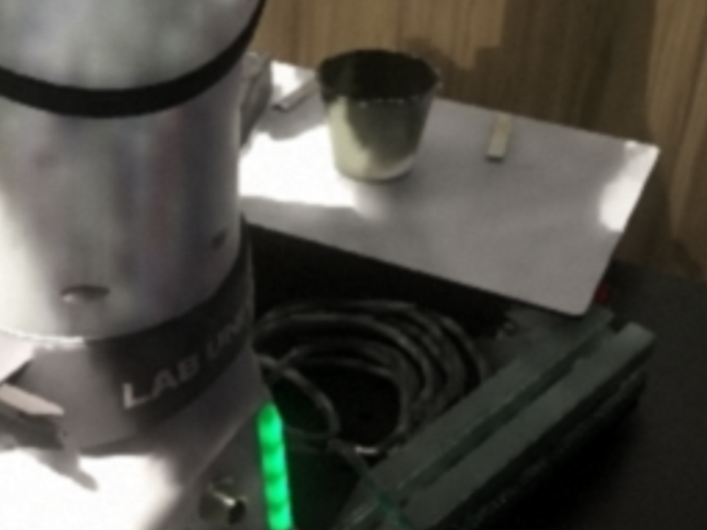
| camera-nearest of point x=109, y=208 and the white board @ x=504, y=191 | point x=109, y=208 |
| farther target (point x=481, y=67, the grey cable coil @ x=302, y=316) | point x=481, y=67 |
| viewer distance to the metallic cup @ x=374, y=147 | 70.4 centimetres |
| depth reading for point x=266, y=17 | 110.0 centimetres |
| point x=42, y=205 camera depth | 36.2 centimetres |
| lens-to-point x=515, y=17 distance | 99.3 centimetres |
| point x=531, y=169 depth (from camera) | 75.3 centimetres |
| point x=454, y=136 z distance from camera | 78.3 centimetres |
